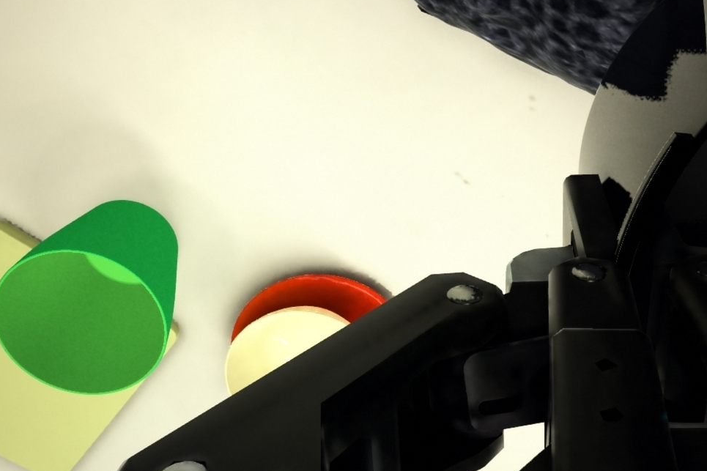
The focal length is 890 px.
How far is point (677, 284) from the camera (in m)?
0.126
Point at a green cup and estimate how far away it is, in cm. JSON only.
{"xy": [111, 286], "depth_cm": 47.6}
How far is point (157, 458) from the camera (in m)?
0.094
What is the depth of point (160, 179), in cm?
45.7
